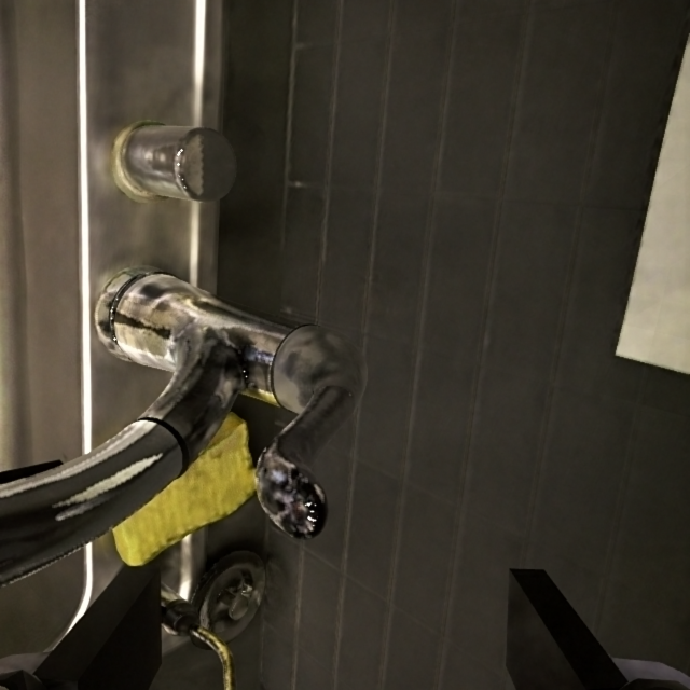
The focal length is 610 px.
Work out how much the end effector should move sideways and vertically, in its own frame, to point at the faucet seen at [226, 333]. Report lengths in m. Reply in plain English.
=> The sideways and vertical offset from the gripper's axis to the faucet seen at [226, 333] is 0.058 metres to the left and 0.041 metres up.
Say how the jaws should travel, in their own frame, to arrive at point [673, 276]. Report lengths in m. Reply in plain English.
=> In the gripper frame, the offset from the fingertips to point [673, 276] is 0.158 metres to the right, 0.070 metres up and 0.168 metres forward.
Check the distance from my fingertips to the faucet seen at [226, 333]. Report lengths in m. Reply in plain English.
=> The distance from the fingertips to the faucet seen at [226, 333] is 0.203 metres.
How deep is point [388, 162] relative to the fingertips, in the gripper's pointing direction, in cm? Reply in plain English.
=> For the fingertips to be even with point [388, 162], the arm must advance 29.0 centimetres.
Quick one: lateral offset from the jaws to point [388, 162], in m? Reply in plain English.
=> The sideways correction needed to align the end effector with point [388, 162] is 0.031 metres to the right.
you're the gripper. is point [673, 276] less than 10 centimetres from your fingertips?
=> Nope.
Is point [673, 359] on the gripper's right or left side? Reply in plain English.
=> In this image, point [673, 359] sits on the gripper's right.
